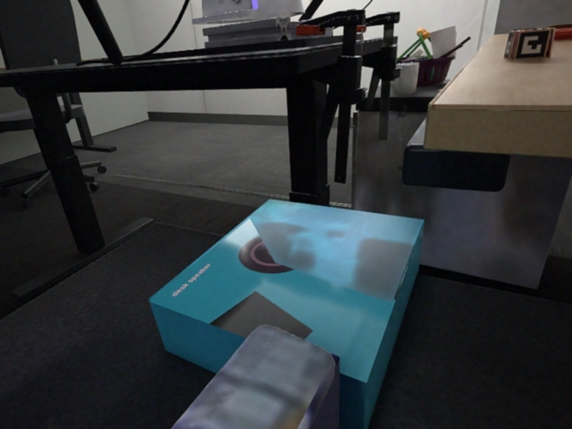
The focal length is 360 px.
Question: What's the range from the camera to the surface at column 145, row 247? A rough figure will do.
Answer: 14 inches

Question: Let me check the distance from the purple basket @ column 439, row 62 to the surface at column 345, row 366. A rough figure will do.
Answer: 46 inches

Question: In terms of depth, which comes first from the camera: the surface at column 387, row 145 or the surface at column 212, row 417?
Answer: the surface at column 212, row 417

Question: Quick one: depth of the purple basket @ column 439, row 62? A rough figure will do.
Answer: 44 inches

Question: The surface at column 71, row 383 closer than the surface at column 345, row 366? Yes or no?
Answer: no

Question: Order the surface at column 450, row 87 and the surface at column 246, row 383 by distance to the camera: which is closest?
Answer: the surface at column 246, row 383

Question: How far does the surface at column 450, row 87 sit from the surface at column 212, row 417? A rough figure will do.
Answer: 11 inches

